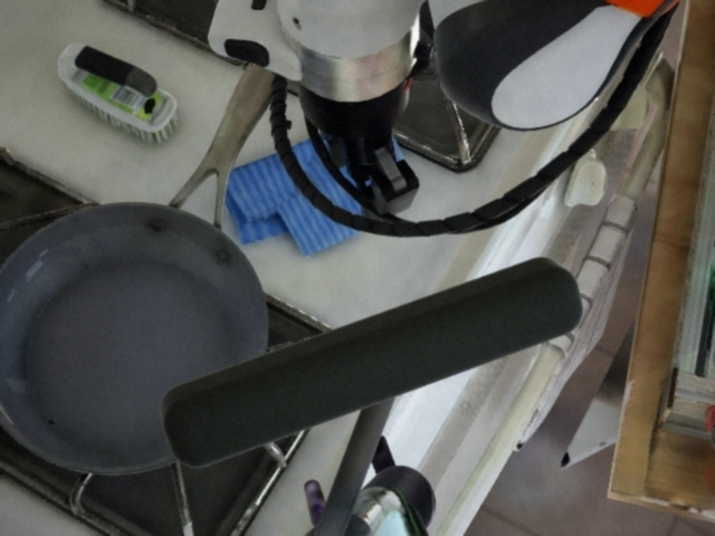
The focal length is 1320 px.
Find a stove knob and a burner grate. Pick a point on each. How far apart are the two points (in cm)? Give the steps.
Stove knob: at (582, 184), depth ≈ 114.2 cm
Burner grate: at (78, 489), depth ≈ 92.9 cm
Gap in the image plane ≈ 45.3 cm
Depth gap = 114.2 - 92.9 = 21.3 cm
Straight-line distance = √(gap in the image plane² + depth gap²) = √(45.3² + 21.3²) = 50.1 cm
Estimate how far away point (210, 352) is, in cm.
96.7
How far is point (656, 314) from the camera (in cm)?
114.3
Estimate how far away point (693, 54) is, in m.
1.263
